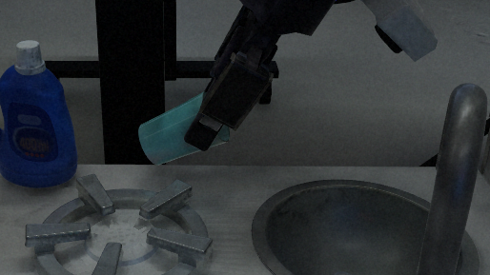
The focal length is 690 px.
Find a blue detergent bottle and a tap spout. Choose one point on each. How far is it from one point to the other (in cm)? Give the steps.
Blue detergent bottle: pixel (35, 164), depth ≈ 59.1 cm
Tap spout: pixel (463, 141), depth ≈ 35.7 cm
Offset in the image plane ≈ 26.0 cm
Depth offset = 59.1 − 35.7 = 23.4 cm
Distance = √(offset in the image plane² + depth offset²) = √(26.0² + 23.4²) = 35.0 cm
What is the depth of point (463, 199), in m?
0.357
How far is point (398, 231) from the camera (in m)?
0.579
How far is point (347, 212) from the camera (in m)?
0.597
